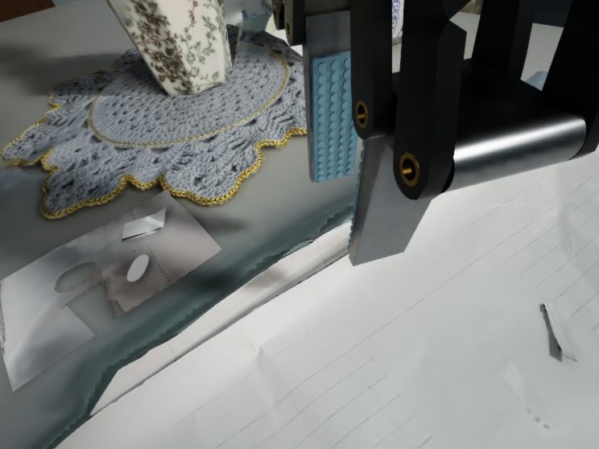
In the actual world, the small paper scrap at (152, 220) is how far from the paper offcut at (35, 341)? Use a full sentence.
A string stretched from the small paper scrap at (152, 220) to the paper offcut at (35, 341) would measure 0.107 metres.
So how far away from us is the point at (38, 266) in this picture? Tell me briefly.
The point at (38, 266) sits 0.221 metres from the camera.
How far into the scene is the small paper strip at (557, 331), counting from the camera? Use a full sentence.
In camera coordinates, the small paper strip at (557, 331) has a depth of 0.147 metres.
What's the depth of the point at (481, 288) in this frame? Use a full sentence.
By my estimate, the point at (481, 288) is 0.164 metres from the camera.
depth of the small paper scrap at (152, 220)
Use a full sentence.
In camera coordinates, the small paper scrap at (152, 220) has a depth of 0.235 metres.
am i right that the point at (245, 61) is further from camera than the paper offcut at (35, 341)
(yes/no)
yes
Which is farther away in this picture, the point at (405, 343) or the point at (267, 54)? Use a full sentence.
In terms of distance to the camera, between the point at (405, 343) and the point at (267, 54) the larger belongs to the point at (267, 54).
